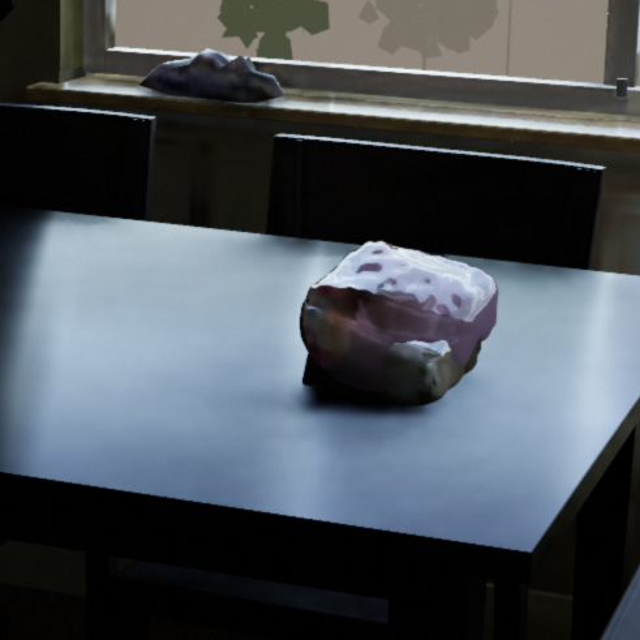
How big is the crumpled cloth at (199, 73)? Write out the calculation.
Physical size: about 19.4 cm
Edge pixels: (155, 69), (277, 82)
Apparent size = sqrt((277 - 155)^2 + (82 - 69)^2) = 123 px
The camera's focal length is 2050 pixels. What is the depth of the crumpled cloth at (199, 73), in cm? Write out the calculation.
Depth = focal length * physical size / apparent size = 2050 * 19.4 / 123 = 323.3 cm
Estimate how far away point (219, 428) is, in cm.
183.6
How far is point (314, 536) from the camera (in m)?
1.625
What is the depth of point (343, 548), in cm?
161.9
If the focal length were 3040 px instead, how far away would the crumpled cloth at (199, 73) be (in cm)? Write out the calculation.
Depth = focal length * physical size / apparent size = 3040 * 19.4 / 123 = 479.5 cm
